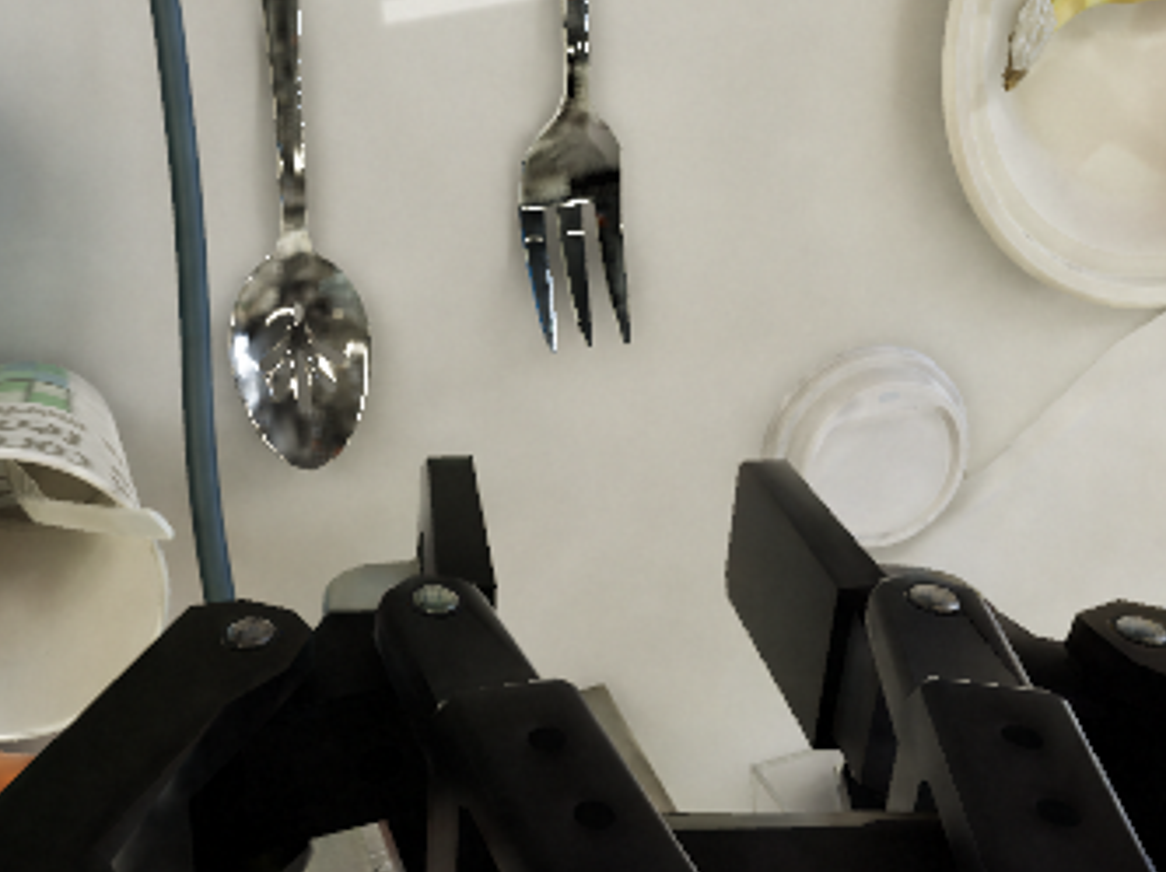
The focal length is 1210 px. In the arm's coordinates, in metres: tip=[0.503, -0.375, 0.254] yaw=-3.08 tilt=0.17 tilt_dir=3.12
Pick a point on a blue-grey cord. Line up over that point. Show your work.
Blue-grey cord: pixel (222, 590)
Going straight down, the gripper lands at: (319, 167)
Offset right in the image ≈ -0.044 m
Offset up in the image ≈ -0.086 m
Image right, in the arm's axes = (cos(yaw), sin(yaw)) = (cos(-3.08), sin(-3.08)) = (-0.998, -0.062)
Image up, in the arm's axes = (-sin(yaw), cos(yaw)) = (0.062, -0.998)
Move = offset right × image right + offset up × image up = -0.044 × (-0.998, -0.062) + (-0.086) × (0.062, -0.998) = (0.039, 0.089) m
Goal = tip + move = (0.503, -0.375) + (0.039, 0.089) = (0.542, -0.286) m
Distance to move = √(0.039² + 0.089²) = 0.097 m
Lined up to begin with (within 0.02 m)? 0.097 ≥ 0.02, so no
